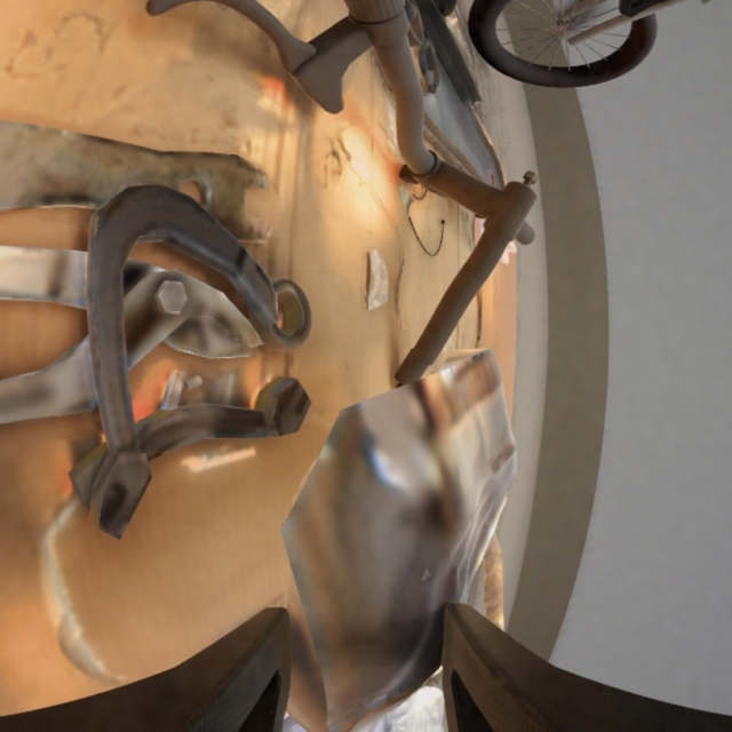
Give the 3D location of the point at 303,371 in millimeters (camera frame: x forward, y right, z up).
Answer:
(235, -40, -3)

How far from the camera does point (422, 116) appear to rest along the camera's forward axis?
0.247 meters

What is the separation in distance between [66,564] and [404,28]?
31.1cm

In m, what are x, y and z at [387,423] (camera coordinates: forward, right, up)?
(0.076, 0.004, -0.012)

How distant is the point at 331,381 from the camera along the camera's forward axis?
0.263 meters

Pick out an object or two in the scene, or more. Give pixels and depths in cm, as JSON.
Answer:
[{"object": "dark grey curved bracket", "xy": [144, 224], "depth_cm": 11.5}, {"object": "small whitish plastic scrap", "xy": [376, 279], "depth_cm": 30.0}]

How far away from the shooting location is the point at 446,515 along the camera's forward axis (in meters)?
0.077

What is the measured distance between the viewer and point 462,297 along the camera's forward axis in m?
0.310

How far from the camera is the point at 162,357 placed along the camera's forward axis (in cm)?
14.7

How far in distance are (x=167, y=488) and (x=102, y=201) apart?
0.126 metres

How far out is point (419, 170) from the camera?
310mm

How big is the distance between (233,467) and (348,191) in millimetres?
212

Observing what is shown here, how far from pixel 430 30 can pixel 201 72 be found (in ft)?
1.412

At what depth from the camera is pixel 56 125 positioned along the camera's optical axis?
0.280 ft

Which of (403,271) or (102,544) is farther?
(403,271)

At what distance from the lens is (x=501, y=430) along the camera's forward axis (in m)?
0.156

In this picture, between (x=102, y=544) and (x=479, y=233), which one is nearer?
(x=102, y=544)

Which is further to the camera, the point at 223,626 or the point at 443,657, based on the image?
the point at 223,626
